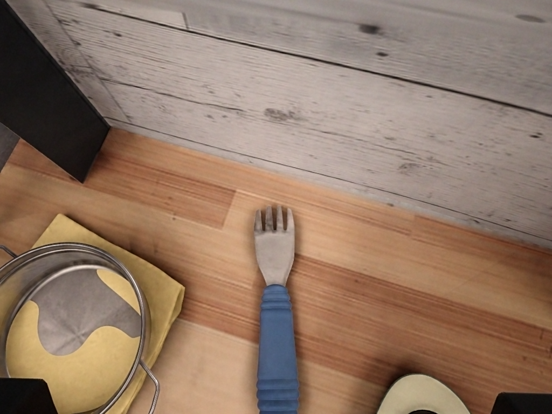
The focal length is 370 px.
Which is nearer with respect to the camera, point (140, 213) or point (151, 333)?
point (151, 333)

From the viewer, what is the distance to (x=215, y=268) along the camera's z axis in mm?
239

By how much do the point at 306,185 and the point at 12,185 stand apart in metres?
0.205

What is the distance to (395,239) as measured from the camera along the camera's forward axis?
9.61 inches

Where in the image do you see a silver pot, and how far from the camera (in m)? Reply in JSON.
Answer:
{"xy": [36, 273], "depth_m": 0.224}

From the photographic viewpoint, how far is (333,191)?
25.5cm

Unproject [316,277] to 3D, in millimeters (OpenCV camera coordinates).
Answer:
(26, 45, 237)

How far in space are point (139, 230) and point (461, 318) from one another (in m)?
0.213

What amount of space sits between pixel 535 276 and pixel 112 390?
264 mm

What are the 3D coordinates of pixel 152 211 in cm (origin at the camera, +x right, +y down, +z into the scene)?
(-8.4, 0.3, 25.2)

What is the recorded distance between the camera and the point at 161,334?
8.65 inches

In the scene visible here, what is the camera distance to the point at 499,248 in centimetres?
24.1

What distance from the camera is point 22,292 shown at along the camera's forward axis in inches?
8.88

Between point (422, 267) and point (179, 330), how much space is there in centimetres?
15.8

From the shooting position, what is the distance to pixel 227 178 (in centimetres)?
25.9

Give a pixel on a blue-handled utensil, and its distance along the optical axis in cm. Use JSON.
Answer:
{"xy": [274, 342], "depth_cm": 21.5}

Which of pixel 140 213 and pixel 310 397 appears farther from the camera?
pixel 140 213

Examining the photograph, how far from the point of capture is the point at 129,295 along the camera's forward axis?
22.7 centimetres

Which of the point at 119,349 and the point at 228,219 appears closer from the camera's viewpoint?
the point at 119,349
